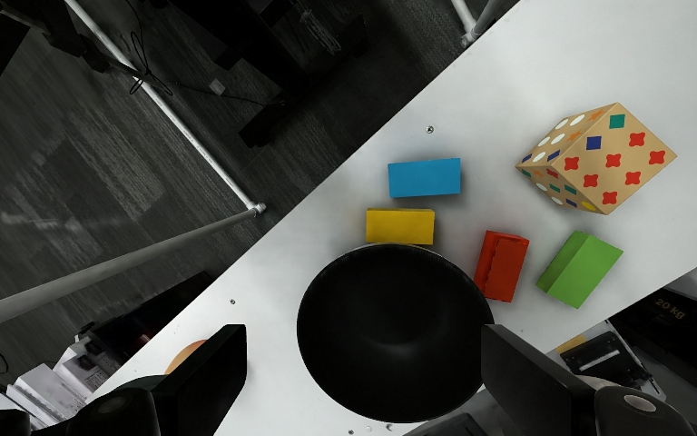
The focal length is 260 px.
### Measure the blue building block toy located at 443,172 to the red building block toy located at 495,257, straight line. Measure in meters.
roughly 0.094 m

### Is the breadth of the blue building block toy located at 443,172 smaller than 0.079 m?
yes

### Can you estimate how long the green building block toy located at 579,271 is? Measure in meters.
roughly 0.064 m

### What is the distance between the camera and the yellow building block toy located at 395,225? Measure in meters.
roughly 0.251 m

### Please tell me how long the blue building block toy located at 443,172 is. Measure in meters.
roughly 0.064 m

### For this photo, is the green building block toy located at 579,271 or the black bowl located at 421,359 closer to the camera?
the green building block toy

